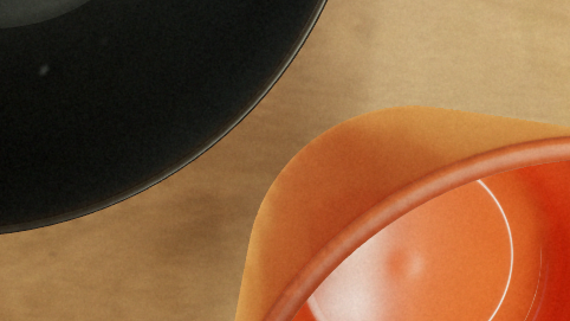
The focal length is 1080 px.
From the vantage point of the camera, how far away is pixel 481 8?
29.7 cm

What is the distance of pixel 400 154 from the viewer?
0.12 meters

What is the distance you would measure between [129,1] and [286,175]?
11.9 centimetres

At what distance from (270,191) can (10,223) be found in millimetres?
72

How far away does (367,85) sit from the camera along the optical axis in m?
0.30

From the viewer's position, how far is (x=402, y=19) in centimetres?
29.5

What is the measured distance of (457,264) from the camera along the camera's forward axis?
0.633 feet

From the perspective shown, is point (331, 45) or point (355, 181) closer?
point (355, 181)

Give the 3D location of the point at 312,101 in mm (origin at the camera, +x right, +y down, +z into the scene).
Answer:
(8, -16, 297)

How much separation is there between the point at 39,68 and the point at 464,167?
0.19m

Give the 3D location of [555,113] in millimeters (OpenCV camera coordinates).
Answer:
(77, -13, 305)

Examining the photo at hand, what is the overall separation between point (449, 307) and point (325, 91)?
0.371ft

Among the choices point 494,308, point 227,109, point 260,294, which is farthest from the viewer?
point 227,109

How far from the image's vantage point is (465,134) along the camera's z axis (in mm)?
124

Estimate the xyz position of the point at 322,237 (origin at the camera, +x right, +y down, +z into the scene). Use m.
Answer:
(0.004, 0.008, 0.112)

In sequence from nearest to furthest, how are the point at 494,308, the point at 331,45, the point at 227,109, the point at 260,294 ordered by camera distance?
the point at 260,294 < the point at 494,308 < the point at 227,109 < the point at 331,45

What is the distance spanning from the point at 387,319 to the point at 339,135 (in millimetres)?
42

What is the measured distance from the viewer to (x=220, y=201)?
0.30 meters

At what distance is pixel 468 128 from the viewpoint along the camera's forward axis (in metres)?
0.13

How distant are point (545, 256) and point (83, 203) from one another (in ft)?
0.32

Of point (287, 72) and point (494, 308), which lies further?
point (287, 72)

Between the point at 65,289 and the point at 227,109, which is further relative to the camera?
the point at 65,289

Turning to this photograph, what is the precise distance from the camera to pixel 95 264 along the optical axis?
0.979ft
